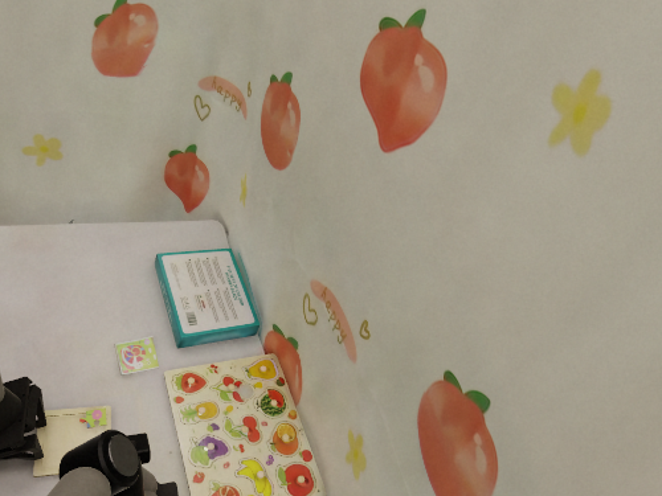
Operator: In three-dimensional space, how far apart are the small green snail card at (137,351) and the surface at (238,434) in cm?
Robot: 24.2
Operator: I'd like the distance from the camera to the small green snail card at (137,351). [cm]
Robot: 105.7
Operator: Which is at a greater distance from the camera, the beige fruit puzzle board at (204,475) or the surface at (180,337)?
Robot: surface at (180,337)
